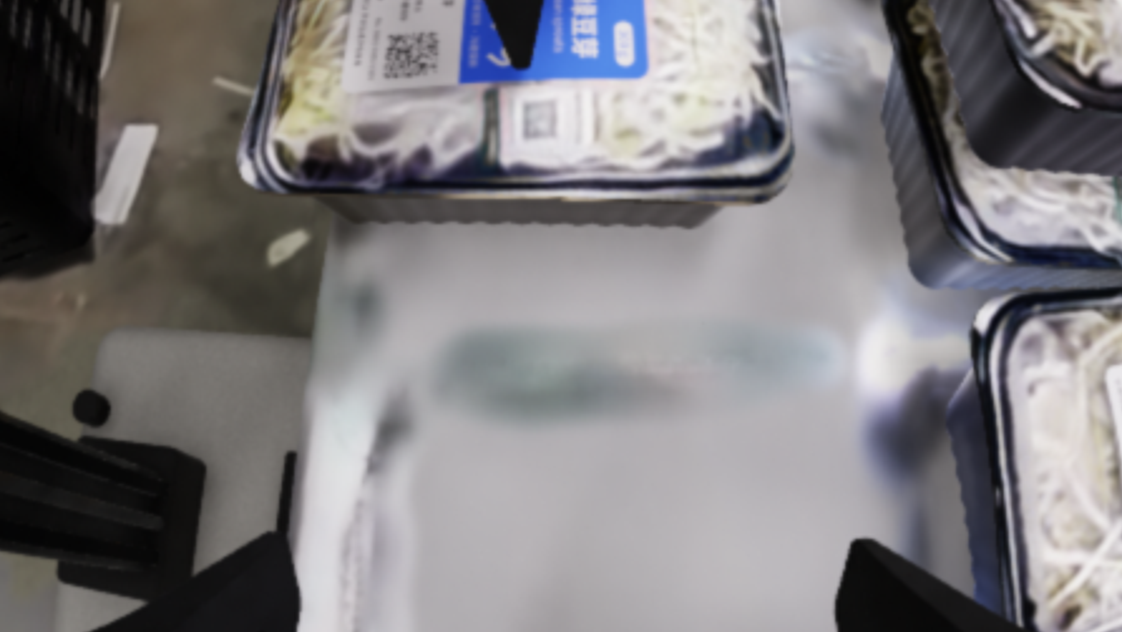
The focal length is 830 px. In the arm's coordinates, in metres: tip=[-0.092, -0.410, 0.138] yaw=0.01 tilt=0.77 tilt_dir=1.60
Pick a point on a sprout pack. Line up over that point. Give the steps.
Sprout pack: at (1110, 524)
Going straight down, the gripper lands at: (571, 591)
Error right in the image ≈ 0.165 m
Error up in the image ≈ 0.010 m
Image right, in the arm's axes = (cos(yaw), sin(yaw)) = (cos(0.01), sin(0.01)) = (1.000, 0.010)
Image up, in the arm's axes = (-sin(yaw), cos(yaw)) = (-0.010, 1.000)
Move = error right * image right + error up * image up = 0.165 * (1.000, 0.010) + 0.010 * (-0.010, 1.000) = (0.165, 0.012) m
New position = tip + move = (-0.092, -0.410) + (0.165, 0.012) = (0.073, -0.398) m
Distance to move = sqrt(0.165^2 + 0.012^2) = 0.165 m
Lined up before the move (within 0.02 m)? 0.165 >= 0.02, so no
